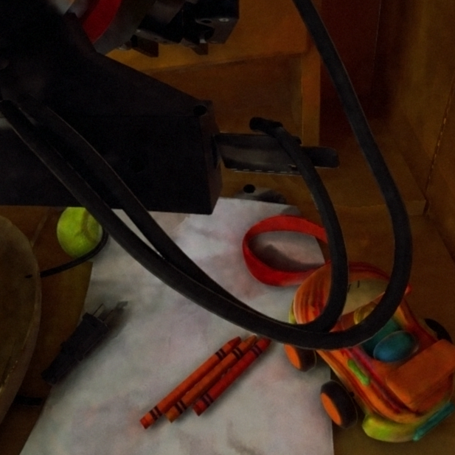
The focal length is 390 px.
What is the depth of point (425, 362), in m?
0.227
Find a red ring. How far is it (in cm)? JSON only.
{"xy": [282, 222], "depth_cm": 36.3}
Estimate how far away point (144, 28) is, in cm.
20.7
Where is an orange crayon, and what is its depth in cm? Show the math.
Pixel: (202, 383)
Edge pixels: (167, 418), (256, 336)
Size in pixels = √((256 − 167)² + (418 − 336)²) = 121 px
Actual size ≈ 8.5 cm
Distance from the camera = focal length × actual size ÷ size in pixels = 390 × 8.5 ÷ 121 = 27.4 cm
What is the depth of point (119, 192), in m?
0.110
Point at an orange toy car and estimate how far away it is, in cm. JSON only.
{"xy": [420, 371], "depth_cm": 22.3}
